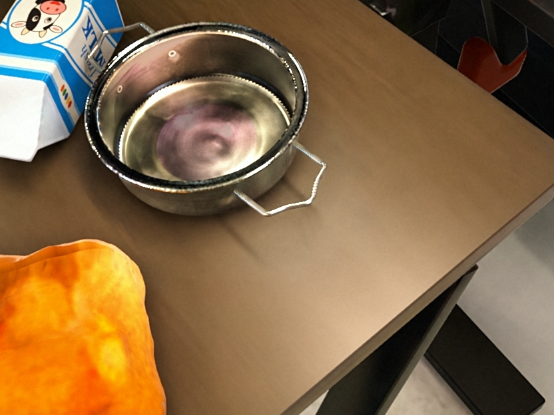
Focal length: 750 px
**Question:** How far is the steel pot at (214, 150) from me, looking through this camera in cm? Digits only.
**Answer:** 35.6

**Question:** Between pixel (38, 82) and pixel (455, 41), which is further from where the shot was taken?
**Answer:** pixel (455, 41)

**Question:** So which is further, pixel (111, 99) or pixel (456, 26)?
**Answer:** pixel (456, 26)

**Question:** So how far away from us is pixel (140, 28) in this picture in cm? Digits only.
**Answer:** 40.8

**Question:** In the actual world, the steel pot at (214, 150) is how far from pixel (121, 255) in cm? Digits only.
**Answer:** 8.6

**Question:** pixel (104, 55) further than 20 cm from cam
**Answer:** Yes.

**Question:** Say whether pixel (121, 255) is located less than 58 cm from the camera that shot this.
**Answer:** Yes.

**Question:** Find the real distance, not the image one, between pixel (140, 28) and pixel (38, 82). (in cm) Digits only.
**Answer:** 8.9

